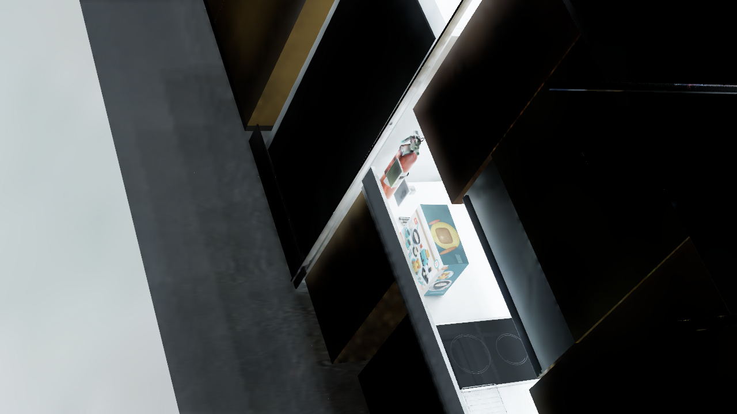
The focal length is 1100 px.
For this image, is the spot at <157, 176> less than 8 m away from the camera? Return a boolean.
True
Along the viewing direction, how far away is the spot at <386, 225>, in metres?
4.47
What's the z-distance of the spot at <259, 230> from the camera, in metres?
5.40
